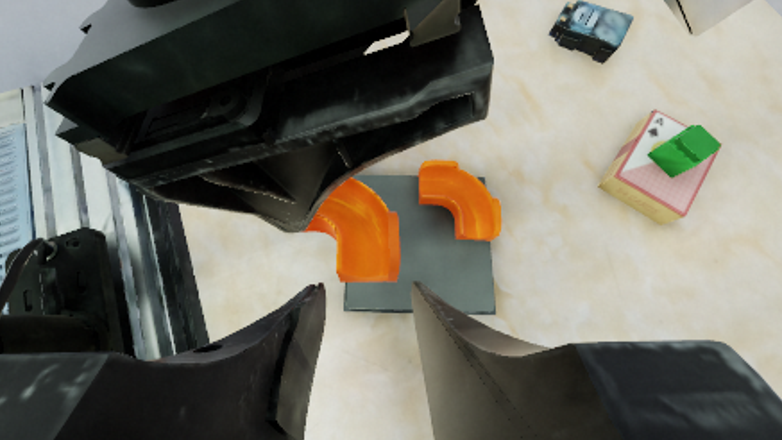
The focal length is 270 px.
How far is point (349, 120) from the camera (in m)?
0.06
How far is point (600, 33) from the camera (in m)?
0.29
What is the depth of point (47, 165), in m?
0.28
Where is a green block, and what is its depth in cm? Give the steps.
Position in the image: (698, 147)
Edges: (674, 136), (695, 166)
Size in pixels = √((695 − 674)² + (166 − 136)²) = 37 px
True size ≈ 3.0 cm
Depth = focal length × true size / size in pixels = 270 × 3.0 / 37 = 21.9 cm
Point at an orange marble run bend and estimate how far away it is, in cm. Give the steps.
Position in the image: (462, 186)
Edges: (420, 164), (497, 237)
Size in pixels = √((497 − 420)² + (237 − 164)²) = 106 px
True size ≈ 8.9 cm
Depth = focal length × true size / size in pixels = 270 × 8.9 / 106 = 22.7 cm
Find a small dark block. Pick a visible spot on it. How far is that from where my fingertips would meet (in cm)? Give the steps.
Where the fingertips would meet: pixel (367, 285), depth ≈ 14.0 cm
Small dark block: pixel (577, 31), depth ≈ 29.3 cm
Ahead = object depth − fingertip depth = 29.3 − 14.0 = 15.3 cm
Right of the fingertips ≈ 21.9 cm
Down from the fingertips ≈ -25.3 cm
Distance = √(ahead² + right² + down²) = √(15.3² + 21.9² + (-25.3)²) = 36.8 cm
